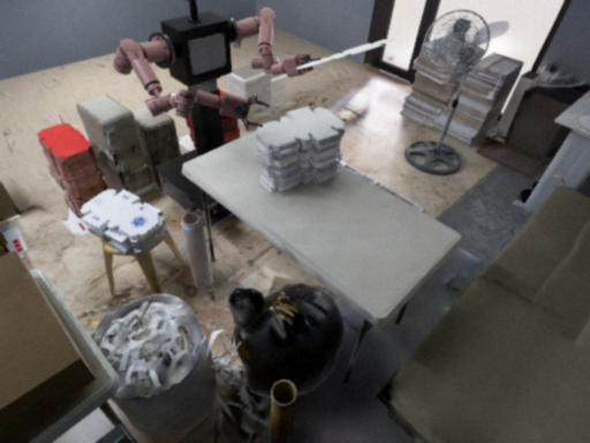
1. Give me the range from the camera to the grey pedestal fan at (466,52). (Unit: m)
2.71 metres.
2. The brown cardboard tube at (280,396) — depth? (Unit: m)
1.46 metres.
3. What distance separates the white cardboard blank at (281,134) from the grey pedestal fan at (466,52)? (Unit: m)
1.84 metres.
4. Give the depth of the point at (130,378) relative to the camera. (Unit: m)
1.28 metres.
